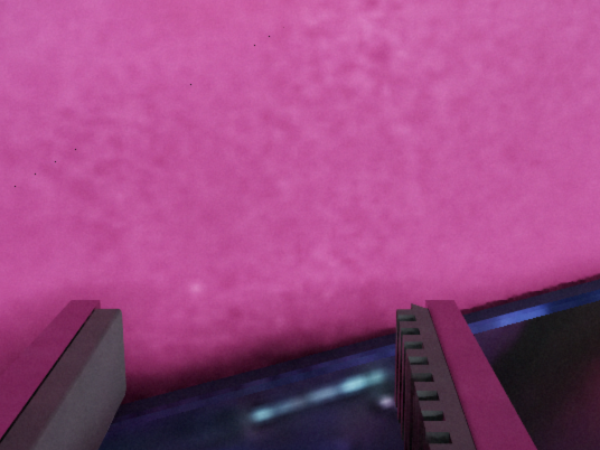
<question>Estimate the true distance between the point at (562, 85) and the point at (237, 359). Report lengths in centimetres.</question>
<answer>6.5 centimeters</answer>
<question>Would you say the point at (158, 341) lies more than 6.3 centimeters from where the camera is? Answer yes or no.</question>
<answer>yes</answer>
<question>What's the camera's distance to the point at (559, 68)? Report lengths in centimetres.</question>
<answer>13.0 centimeters</answer>
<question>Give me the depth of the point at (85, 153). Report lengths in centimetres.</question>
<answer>11.8 centimeters</answer>
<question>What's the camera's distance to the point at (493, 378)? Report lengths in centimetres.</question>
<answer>8.5 centimeters</answer>
